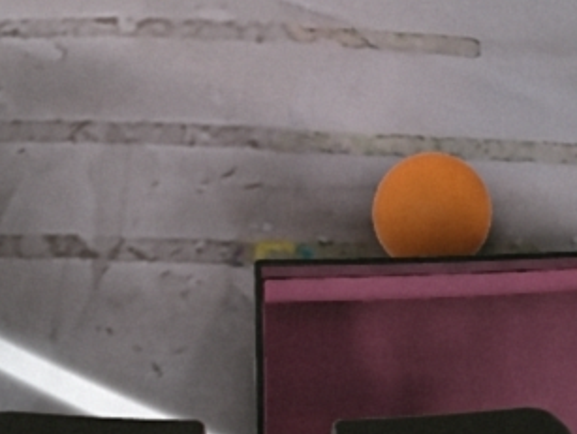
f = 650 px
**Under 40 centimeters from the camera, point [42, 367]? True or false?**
true

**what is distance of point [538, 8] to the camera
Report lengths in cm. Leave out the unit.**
24.9

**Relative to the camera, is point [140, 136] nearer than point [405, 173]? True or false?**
false

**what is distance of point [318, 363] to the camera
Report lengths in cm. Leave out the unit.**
19.7

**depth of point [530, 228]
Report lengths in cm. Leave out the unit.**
23.2

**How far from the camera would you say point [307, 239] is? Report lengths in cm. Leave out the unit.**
22.8

